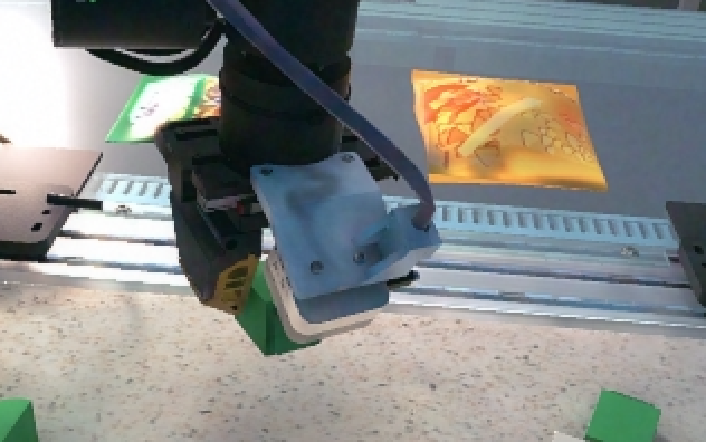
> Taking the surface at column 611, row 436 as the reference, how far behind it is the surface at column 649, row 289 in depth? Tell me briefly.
Close to 14 cm.
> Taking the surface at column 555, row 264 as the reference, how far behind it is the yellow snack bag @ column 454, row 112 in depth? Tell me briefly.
Close to 12 cm.
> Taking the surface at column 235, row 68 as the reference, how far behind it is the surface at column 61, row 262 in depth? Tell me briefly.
Close to 21 cm.
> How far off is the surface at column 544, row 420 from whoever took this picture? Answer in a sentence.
The camera is 50 cm from the surface at column 544, row 420.
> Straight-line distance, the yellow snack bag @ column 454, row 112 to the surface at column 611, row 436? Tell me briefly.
Looks like 34 cm.
